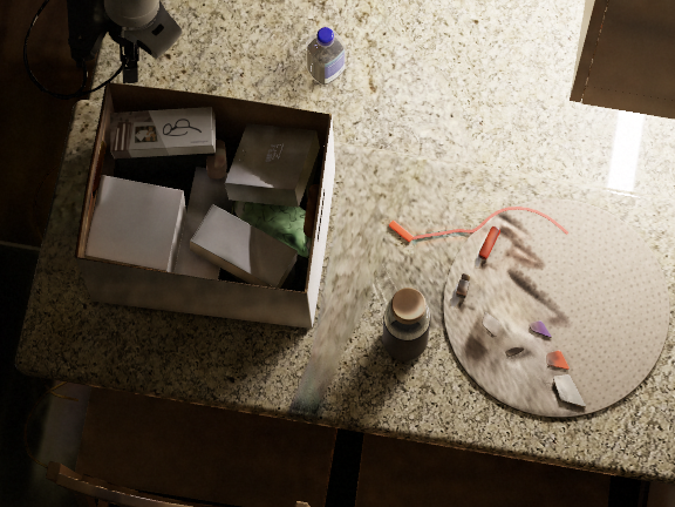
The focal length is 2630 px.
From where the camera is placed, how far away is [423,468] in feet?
15.926

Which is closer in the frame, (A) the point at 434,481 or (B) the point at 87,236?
(B) the point at 87,236

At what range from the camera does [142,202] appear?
441.1 centimetres

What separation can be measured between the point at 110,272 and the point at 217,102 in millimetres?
342

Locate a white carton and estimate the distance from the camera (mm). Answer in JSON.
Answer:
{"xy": [247, 247], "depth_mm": 4404}

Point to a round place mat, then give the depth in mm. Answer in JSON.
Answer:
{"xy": [615, 289], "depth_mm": 4595}

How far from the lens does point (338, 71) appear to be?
4.793 metres

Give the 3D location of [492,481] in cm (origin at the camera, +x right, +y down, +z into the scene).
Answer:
(28.7, 42.1, 484.8)

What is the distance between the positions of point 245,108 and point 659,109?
730mm

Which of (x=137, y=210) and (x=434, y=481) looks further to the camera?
(x=434, y=481)

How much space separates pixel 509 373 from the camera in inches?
179.22

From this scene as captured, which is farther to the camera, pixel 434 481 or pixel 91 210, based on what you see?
pixel 434 481

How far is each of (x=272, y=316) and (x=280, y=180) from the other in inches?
9.94

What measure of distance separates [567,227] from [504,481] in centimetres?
52.6

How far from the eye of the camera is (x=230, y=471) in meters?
4.853

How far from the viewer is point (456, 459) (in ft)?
15.942

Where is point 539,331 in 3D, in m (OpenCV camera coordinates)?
(0.352, 0.136, 4.568)

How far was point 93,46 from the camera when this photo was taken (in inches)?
166.20

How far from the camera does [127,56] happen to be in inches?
167.12
